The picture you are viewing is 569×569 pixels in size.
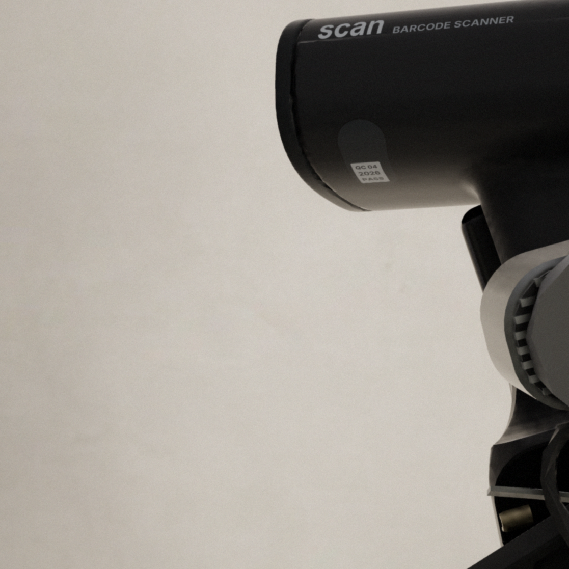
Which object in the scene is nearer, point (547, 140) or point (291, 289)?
point (547, 140)

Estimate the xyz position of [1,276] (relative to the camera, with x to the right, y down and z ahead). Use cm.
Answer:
(-8.2, -0.2, 66.7)

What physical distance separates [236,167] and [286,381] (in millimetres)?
67

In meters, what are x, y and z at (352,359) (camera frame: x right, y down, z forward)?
(0.019, 0.022, 0.653)

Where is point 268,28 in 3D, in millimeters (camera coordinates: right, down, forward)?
(-5, -77, 684)

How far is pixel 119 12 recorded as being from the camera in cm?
68.9

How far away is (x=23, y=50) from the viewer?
68.7cm

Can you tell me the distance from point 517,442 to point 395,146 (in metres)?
0.099

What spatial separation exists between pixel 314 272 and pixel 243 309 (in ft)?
0.076

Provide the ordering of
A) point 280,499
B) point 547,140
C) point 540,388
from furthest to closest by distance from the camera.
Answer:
point 280,499, point 547,140, point 540,388

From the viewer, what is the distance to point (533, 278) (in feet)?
1.199

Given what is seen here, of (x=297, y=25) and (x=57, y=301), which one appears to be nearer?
(x=297, y=25)

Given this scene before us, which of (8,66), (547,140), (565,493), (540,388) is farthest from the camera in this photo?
(8,66)

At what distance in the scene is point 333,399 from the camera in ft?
2.132

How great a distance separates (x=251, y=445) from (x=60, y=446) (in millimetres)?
55

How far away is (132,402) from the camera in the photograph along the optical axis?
25.72 inches

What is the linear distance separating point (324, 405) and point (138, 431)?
54mm

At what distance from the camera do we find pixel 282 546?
639 mm

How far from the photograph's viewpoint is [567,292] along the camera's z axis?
360 mm

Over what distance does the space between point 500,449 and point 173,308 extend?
23.3 cm

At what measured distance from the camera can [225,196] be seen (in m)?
0.670

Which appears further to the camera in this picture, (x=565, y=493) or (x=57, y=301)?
(x=57, y=301)

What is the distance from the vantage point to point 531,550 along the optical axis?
42.1 centimetres
